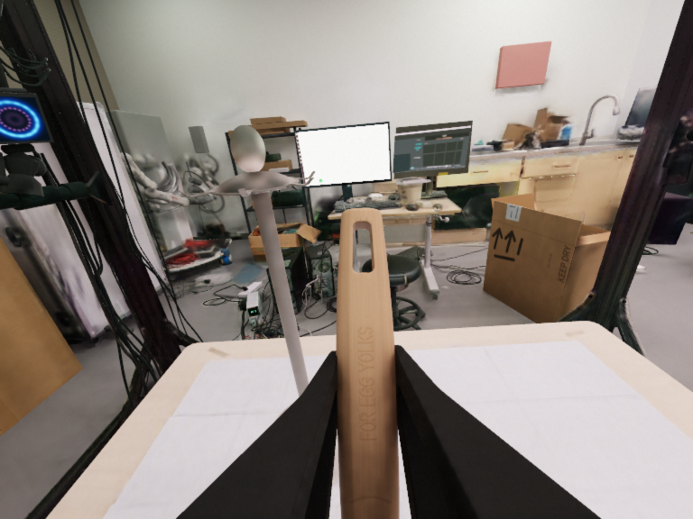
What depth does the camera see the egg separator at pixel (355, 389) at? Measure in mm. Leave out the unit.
97
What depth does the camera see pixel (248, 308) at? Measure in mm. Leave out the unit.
1665
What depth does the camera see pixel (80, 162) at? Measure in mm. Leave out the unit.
938
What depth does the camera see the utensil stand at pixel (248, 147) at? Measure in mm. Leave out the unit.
235
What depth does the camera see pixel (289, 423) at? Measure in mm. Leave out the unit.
64
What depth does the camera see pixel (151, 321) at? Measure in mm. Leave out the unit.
1188
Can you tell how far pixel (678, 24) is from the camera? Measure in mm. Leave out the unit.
818
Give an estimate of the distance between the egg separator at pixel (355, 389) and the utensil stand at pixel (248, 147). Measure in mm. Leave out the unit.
219
